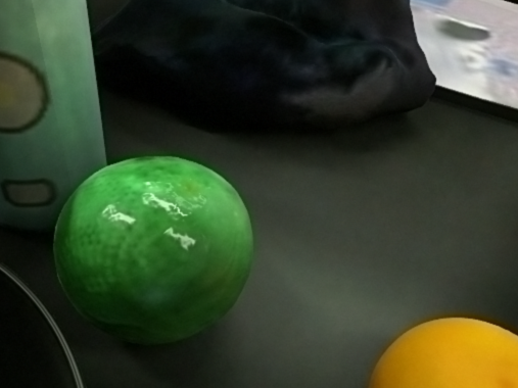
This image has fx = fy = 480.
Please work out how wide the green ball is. Approximately 75 mm.
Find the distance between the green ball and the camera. Approximately 167 mm.
